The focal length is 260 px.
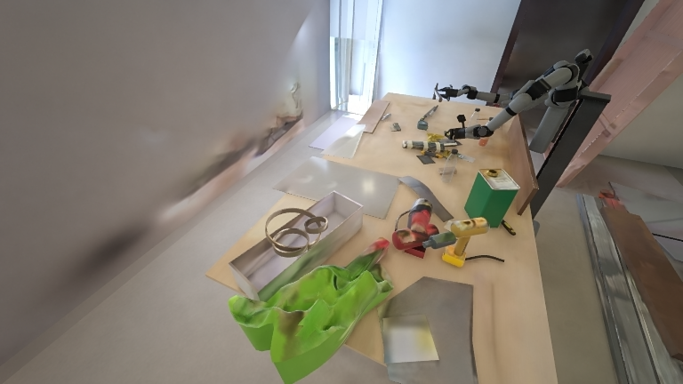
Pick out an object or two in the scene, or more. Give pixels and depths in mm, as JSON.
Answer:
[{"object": "metal can", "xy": [492, 185], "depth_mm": 1089}, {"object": "green bag", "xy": [316, 319], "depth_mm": 700}, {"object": "large grey sheet", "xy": [317, 183], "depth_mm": 1479}, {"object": "brown panel", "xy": [647, 268], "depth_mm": 1868}, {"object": "metal profile", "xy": [614, 271], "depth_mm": 1920}]

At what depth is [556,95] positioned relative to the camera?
53.22 inches

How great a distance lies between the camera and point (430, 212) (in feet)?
3.885

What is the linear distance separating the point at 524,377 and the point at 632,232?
235.1 cm

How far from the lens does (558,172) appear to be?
1.617 metres

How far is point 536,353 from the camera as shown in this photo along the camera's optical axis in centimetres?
80.0

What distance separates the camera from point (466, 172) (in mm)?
1580

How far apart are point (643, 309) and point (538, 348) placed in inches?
64.10

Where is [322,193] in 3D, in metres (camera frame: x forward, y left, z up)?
(1.409, 0.104, -0.007)

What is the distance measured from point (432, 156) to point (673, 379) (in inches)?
68.17

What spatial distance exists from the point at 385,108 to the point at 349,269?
1.793 m

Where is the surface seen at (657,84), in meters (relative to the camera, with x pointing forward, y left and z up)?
(2.046, -2.486, 0.843)

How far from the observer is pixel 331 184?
1473mm

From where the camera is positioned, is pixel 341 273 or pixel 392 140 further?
pixel 392 140

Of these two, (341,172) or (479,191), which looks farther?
(341,172)

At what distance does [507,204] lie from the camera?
1.121m

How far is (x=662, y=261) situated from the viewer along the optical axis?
191.9cm

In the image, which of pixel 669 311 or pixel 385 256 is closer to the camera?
pixel 385 256
